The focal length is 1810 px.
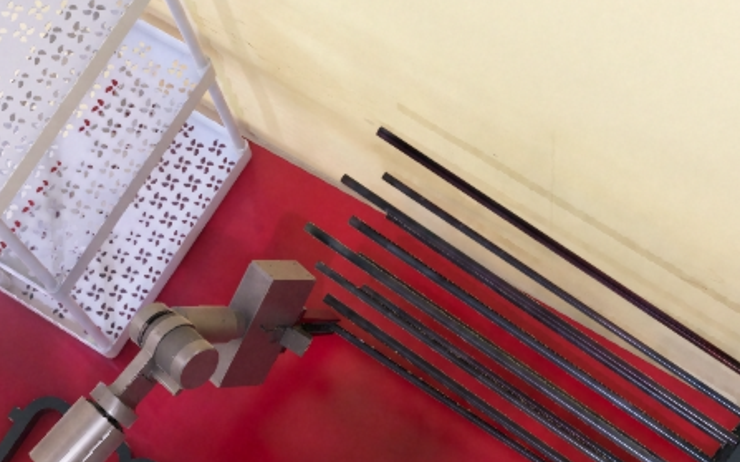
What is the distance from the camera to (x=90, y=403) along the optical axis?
2.119 m

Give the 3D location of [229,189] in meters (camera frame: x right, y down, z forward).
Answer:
(-0.194, -0.057, 2.483)

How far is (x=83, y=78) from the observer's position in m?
1.915

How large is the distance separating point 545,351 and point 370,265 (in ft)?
0.814

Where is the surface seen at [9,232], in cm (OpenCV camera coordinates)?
(-39.2, 0.2, 195.0)

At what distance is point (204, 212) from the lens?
2.441m

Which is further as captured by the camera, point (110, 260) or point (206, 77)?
point (110, 260)

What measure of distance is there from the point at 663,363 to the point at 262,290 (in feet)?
1.658

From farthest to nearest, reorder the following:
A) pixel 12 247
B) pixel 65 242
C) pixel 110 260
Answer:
pixel 110 260
pixel 65 242
pixel 12 247

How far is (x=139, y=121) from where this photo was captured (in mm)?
2225

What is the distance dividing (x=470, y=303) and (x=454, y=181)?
0.597 feet

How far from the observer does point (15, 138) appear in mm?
1929

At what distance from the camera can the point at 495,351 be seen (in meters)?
1.855

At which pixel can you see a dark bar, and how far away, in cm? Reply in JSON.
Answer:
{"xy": [653, 308], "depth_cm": 185.8}

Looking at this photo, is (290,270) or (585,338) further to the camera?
(290,270)

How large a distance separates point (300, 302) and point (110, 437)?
12.85 inches

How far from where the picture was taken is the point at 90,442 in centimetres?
206.0

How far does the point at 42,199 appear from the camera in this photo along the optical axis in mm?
2205
